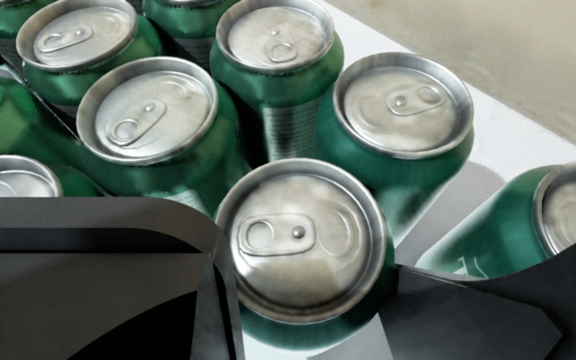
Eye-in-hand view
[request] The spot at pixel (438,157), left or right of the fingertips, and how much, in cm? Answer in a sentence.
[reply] The left/right displacement of the spot at pixel (438,157) relative to the tool tip is 5.7 cm right.
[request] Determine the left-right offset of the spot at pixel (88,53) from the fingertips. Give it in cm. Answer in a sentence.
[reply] Taken left-right from the claw, the spot at pixel (88,53) is located 8.8 cm left.
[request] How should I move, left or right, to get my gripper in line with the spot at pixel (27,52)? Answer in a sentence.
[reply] For alignment with the spot at pixel (27,52), the direction of travel is left.
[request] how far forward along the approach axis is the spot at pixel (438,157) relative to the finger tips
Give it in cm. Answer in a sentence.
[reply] Looking down the gripper's axis, the fingertips are behind the spot at pixel (438,157) by 0.8 cm.
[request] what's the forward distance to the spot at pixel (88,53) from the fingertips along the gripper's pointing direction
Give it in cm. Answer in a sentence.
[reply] Looking down the gripper's axis, the fingertips are behind the spot at pixel (88,53) by 5.8 cm.
